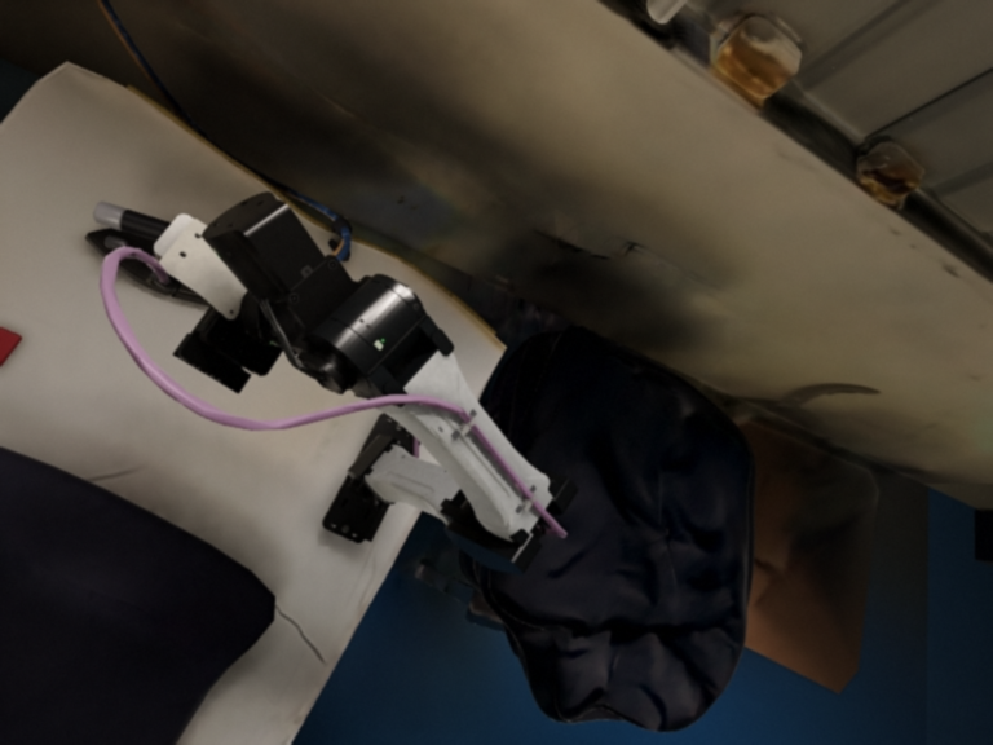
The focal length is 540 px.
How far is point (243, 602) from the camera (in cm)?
73.5
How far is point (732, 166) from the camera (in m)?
1.146
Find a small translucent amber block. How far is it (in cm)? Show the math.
Pixel: (762, 61)
Edge pixels: (731, 33), (785, 82)
Span in pixels = sqrt((785 - 731)^2 + (82 - 33)^2) = 73 px
True span ≈ 12.9 cm
Distance from the camera = focal length * true span / span in pixels = 540 * 12.9 / 73 = 95.4 cm
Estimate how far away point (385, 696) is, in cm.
155.0
